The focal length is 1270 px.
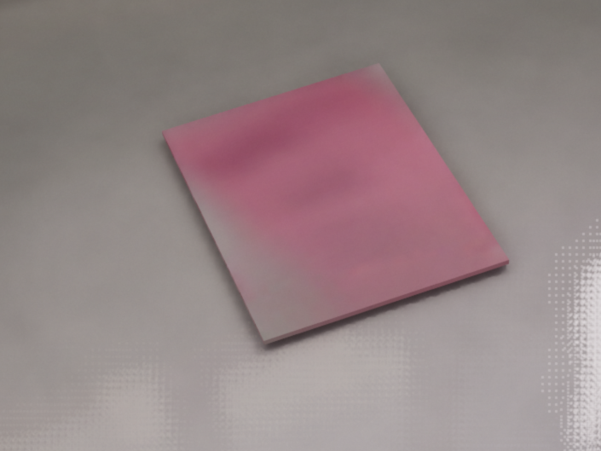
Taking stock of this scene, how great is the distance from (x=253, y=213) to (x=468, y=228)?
3.7 centimetres

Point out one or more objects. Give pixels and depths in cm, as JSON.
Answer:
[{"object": "pink card", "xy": [310, 245], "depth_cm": 21.7}]

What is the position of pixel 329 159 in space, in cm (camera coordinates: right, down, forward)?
(0.5, -1.2, 22.8)

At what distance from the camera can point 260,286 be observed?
21.3 centimetres

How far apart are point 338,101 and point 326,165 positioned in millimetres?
15

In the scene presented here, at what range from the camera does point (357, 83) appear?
0.238 metres

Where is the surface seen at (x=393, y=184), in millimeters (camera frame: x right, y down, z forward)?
(16, -7, 223)

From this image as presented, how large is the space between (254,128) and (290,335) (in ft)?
0.147

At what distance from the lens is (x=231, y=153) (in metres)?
0.230

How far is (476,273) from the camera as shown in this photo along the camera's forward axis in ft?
0.696

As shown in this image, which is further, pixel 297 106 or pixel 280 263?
pixel 297 106

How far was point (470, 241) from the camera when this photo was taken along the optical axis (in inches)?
8.46

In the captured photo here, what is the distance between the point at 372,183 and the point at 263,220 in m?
0.020

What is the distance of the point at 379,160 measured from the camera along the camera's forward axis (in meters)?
0.227

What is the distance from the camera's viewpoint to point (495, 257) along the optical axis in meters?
0.213

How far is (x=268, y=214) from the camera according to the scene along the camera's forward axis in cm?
22.2

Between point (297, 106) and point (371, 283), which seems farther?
point (297, 106)
